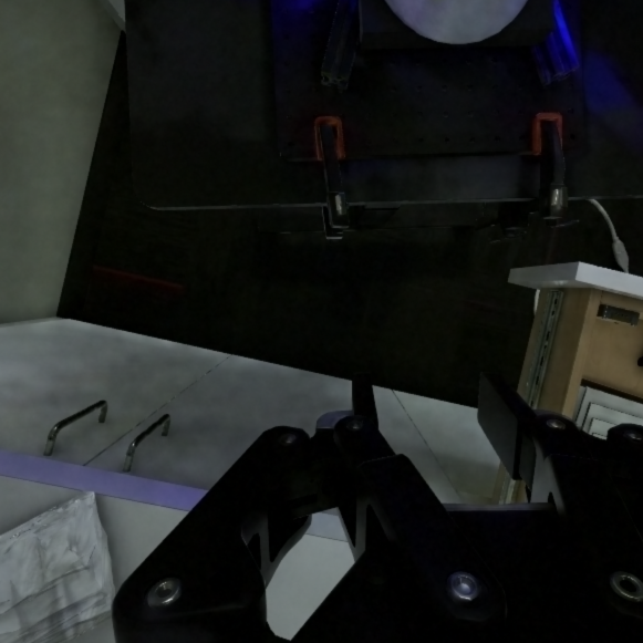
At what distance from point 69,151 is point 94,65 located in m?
0.211

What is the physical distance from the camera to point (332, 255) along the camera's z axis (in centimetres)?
120.1

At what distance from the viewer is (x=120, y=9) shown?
0.979m

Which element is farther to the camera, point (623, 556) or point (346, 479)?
point (346, 479)

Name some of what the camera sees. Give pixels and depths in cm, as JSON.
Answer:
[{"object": "crumpled white paper", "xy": [33, 592], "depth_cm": 32.2}]

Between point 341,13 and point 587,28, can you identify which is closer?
point 341,13

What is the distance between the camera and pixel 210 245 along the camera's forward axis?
1203 mm

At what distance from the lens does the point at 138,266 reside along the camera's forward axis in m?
1.210

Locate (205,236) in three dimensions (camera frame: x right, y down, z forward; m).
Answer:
(-0.321, -0.242, 1.201)

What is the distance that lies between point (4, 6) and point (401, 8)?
761 millimetres

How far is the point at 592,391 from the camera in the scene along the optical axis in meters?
0.499

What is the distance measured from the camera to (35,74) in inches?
32.64

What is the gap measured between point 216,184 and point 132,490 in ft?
0.934

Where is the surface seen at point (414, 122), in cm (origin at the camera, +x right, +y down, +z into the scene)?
(9.1, -19.5, 39.7)

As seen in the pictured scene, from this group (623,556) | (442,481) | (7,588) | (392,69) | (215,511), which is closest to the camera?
(623,556)

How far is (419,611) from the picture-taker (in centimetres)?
7.1

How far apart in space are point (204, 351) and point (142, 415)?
0.490 metres

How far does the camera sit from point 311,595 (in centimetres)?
37.2
